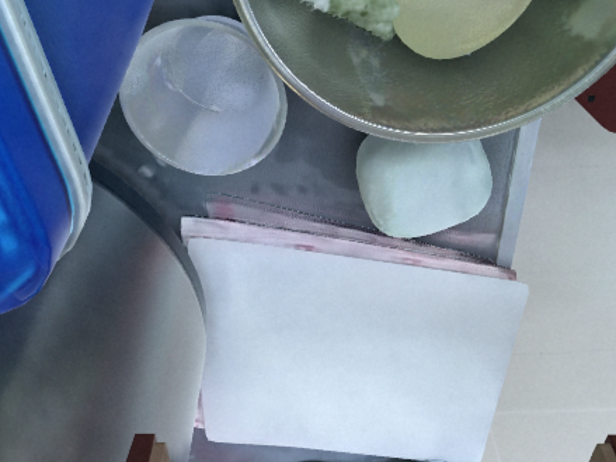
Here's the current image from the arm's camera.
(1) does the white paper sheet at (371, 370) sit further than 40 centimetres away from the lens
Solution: Yes
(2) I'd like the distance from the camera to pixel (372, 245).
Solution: Estimated at 50.4 centimetres.
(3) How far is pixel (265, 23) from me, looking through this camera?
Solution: 34.2 centimetres or so.
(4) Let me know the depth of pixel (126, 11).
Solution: I'd estimate 25.8 centimetres.
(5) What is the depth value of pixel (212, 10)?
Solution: 41.4 centimetres from the camera.
